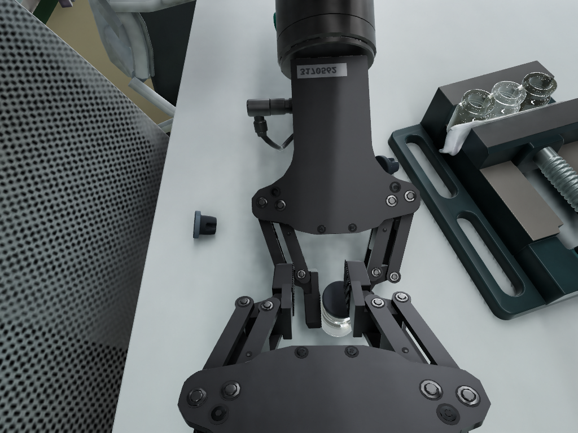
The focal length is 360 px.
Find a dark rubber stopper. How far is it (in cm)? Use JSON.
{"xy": [209, 226], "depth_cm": 24.4}
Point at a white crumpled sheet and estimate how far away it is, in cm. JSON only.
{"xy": [459, 137], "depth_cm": 23.6}
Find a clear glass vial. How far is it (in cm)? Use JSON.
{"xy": [481, 105], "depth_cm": 23.9}
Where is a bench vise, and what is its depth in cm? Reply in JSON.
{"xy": [543, 276], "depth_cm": 20.5}
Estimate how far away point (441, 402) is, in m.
0.104
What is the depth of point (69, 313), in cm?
22.4
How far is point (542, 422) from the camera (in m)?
0.184
